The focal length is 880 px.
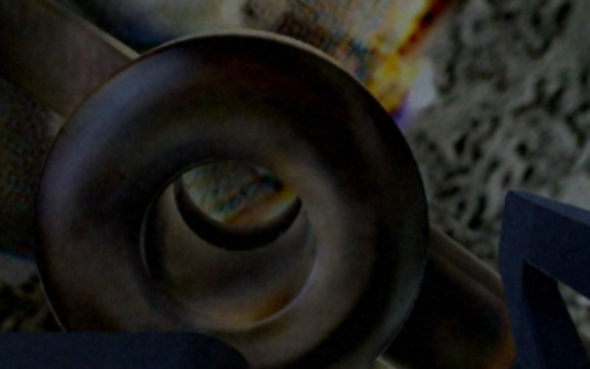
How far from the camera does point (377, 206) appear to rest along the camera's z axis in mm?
148

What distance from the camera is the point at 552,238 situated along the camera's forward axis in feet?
0.419

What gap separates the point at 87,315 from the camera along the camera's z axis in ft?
0.497

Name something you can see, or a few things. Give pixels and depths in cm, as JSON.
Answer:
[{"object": "dark burner cap", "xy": [371, 267], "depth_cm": 15.0}]

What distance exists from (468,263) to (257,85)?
0.078 meters

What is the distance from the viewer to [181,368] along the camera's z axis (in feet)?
0.226

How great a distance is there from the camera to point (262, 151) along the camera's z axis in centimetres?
14.4

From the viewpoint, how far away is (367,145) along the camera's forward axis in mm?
146

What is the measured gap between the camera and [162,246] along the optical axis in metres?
0.163

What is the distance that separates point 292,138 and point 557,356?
0.053 m

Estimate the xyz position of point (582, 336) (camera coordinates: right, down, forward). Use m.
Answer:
(0.067, 0.035, 0.206)

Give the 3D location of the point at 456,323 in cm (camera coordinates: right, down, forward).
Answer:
(3.5, 3.0, 19.0)

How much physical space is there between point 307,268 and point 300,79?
0.106ft

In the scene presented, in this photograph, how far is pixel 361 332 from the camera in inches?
6.04
